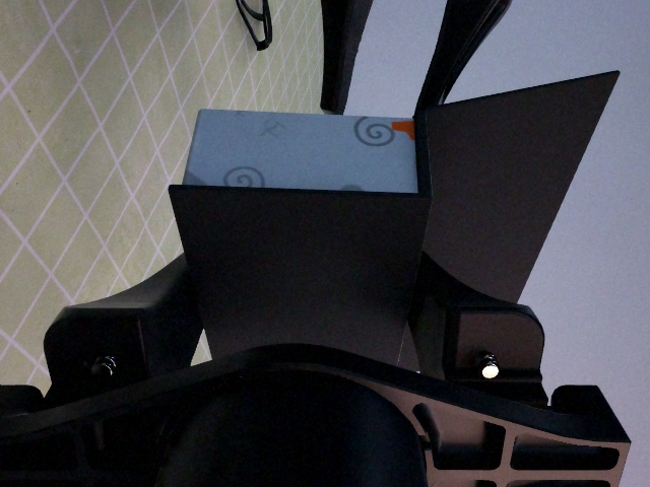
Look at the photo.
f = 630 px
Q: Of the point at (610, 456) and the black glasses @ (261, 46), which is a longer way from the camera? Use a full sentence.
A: Measured from the camera, the farther of the point at (610, 456) and the black glasses @ (261, 46) is the black glasses @ (261, 46).
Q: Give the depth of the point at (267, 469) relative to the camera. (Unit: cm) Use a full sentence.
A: The distance between the lens and the point at (267, 469) is 10.3 cm.
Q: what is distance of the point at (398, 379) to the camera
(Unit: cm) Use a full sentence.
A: From the look of it, the point at (398, 379) is 12.9 cm from the camera.
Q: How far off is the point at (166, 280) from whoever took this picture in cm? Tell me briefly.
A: The point at (166, 280) is at a depth of 18.2 cm.
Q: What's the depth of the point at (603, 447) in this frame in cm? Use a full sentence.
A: From where the picture was taken, the point at (603, 447) is about 14.0 cm away.
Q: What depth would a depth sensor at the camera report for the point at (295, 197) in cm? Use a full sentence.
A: The range from the camera to the point at (295, 197) is 15.9 cm.
